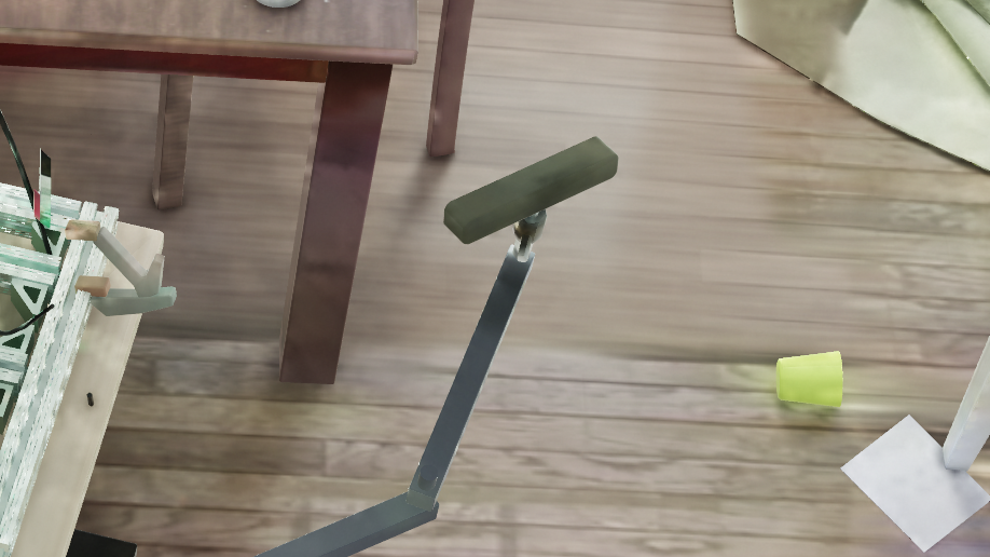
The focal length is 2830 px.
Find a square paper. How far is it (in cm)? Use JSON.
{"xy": [901, 488], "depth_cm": 385.2}
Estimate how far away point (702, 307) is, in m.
4.006
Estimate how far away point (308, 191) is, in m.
3.510
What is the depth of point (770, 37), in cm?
433.2
